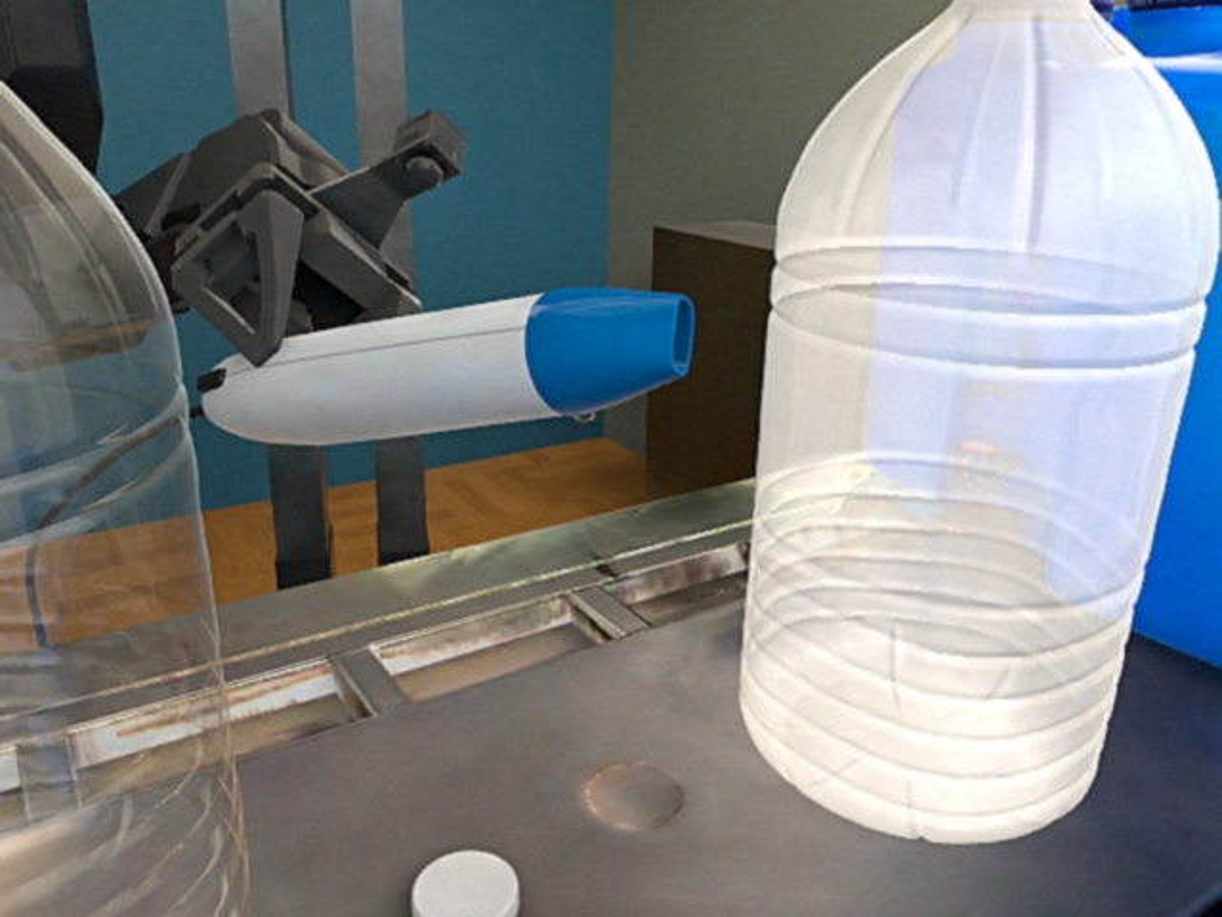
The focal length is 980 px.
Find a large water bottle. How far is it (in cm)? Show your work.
Location: (890, 681)
Endpoints: (764, 364), (1170, 459)
Apparent span = √((1170 − 764)² + (459 − 364)²) = 417 px
Physical span ≈ 17.5 cm
Distance from the camera = focal length × physical span ÷ apparent span = 980 × 17.5 ÷ 417 = 41.1 cm
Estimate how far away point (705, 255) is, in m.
2.098
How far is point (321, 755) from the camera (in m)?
0.528
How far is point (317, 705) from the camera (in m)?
0.637
